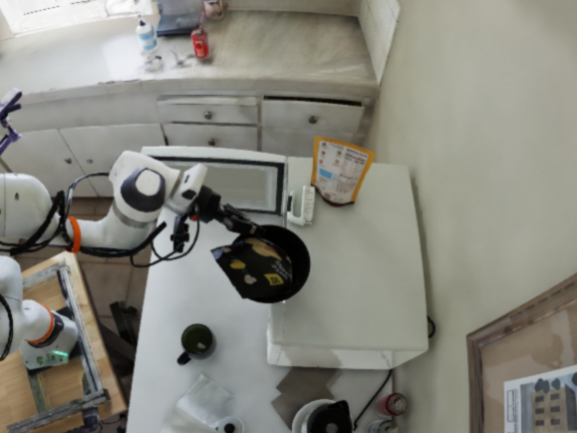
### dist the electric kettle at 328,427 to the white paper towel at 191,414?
15.6 inches

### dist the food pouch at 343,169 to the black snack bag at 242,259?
13.2 inches

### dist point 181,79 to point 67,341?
40.5 inches

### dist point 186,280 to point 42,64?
49.8 inches

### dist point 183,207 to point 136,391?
25.1 inches

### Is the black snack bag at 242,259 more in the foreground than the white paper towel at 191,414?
yes

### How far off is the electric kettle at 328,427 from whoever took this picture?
32.4 inches

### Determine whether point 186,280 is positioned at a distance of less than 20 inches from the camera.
no

